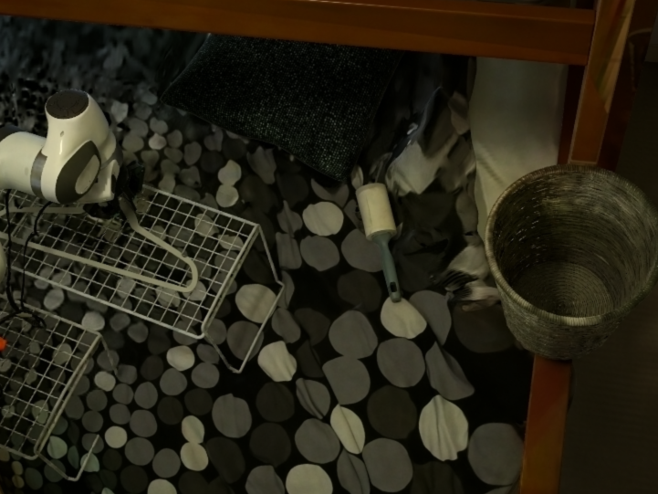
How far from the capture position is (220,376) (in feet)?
6.475

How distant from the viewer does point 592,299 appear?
1.818 m

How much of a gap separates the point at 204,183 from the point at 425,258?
0.508 metres

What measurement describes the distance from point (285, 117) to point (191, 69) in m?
0.258

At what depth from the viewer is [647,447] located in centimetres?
261.6

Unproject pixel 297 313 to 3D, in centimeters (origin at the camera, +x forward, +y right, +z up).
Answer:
(201.4, -6.0, -12.9)

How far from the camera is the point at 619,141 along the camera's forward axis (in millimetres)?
2156

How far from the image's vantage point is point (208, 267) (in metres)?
2.091

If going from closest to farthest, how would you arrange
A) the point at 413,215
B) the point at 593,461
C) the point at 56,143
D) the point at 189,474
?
the point at 56,143, the point at 189,474, the point at 413,215, the point at 593,461

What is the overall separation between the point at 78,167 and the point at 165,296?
48.0 centimetres

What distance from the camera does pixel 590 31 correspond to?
4.591 feet

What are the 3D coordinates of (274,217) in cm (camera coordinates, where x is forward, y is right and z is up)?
(211.2, -11.1, 5.9)

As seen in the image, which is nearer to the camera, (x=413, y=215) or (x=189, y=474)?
(x=189, y=474)

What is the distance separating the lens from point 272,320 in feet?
6.701

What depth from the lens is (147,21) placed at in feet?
5.144

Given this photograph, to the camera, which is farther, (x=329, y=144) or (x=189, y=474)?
(x=329, y=144)

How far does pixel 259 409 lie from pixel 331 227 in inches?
15.33

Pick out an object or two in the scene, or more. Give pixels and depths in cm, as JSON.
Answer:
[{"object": "white hanger", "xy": [129, 213], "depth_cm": 196.2}, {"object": "lint roller", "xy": [373, 227], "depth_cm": 201.7}, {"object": "woven basket", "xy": [558, 326], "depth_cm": 157.1}, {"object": "white wire rack", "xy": [205, 334], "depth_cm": 185.7}, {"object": "wire shelf", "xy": [97, 341], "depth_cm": 183.4}]
